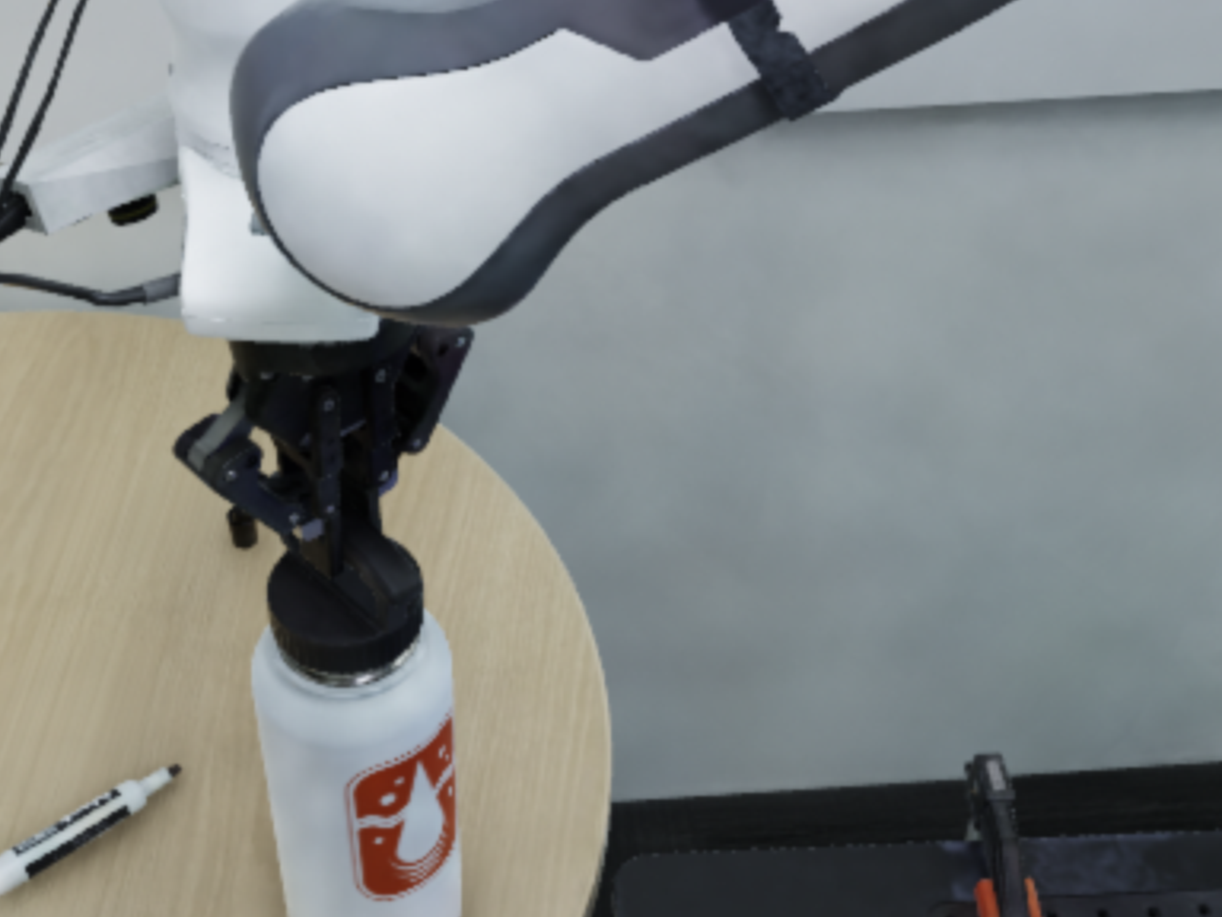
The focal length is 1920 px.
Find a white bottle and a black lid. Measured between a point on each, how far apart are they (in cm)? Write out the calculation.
White bottle: pixel (383, 727), depth: about 83.5 cm
Black lid: pixel (345, 632), depth: about 81.2 cm
Difference across the image: about 4.6 cm
Depth difference = 83.5 - 81.2 = 2.3 cm
Straight-line distance = sqrt(difference across the image^2 + depth difference^2) = sqrt(4.6^2 + 2.3^2) = 5.1 cm
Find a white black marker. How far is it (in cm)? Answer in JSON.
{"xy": [17, 867], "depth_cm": 100.7}
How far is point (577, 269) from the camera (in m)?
1.406
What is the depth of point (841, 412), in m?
1.526
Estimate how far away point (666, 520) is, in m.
1.603
